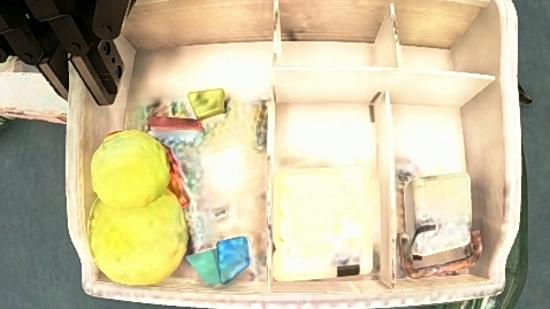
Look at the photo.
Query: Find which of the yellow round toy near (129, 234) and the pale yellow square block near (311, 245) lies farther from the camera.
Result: It would be the pale yellow square block.
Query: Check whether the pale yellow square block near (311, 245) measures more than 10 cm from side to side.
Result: No
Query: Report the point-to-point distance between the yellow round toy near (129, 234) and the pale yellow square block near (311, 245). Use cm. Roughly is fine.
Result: It comes to 8 cm.
